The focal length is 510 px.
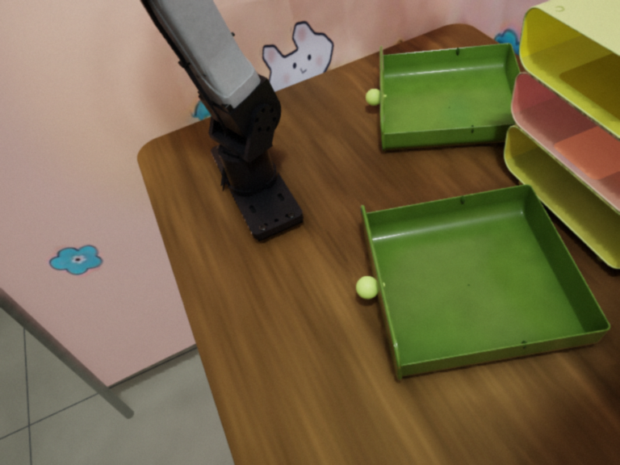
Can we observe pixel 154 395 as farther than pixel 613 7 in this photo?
Yes

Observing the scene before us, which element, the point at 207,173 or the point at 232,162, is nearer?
the point at 232,162

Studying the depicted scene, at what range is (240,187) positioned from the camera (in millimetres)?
674

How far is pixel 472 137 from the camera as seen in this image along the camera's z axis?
26.95 inches

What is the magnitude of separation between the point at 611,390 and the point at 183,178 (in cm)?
58.9

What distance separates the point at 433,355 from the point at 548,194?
0.817 ft

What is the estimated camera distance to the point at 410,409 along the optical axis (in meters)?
0.486

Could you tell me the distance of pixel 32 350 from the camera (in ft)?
4.965

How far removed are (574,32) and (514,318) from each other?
310mm

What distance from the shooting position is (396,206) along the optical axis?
0.656m

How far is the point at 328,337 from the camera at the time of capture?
55.0 centimetres

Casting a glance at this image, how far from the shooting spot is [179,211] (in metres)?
0.715

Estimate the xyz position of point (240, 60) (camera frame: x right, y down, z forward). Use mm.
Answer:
(-76, -188, 562)

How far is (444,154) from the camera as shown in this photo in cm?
70.4

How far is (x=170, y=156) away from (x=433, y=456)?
570 mm

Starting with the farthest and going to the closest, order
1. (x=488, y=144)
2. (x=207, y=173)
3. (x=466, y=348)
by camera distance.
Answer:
(x=207, y=173), (x=488, y=144), (x=466, y=348)

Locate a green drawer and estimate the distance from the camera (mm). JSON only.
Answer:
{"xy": [471, 78], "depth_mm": 802}

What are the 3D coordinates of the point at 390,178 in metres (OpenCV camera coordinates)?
(0.108, -0.073, 0.691)
